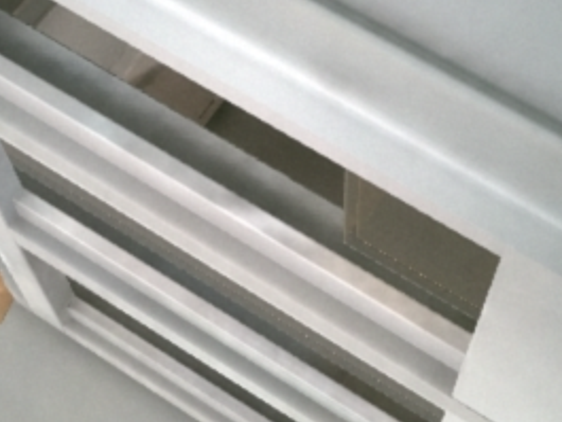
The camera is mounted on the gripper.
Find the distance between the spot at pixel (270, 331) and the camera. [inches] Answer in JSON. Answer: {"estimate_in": 14.3}
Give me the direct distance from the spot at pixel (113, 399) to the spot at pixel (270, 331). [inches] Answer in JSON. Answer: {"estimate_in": 4.7}
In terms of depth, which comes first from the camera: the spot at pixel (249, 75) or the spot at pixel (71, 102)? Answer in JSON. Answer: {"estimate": "spot at pixel (249, 75)"}
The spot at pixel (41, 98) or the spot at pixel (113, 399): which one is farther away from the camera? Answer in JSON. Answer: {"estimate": "spot at pixel (113, 399)"}
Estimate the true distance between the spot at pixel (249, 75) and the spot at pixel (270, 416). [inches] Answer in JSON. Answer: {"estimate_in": 10.8}
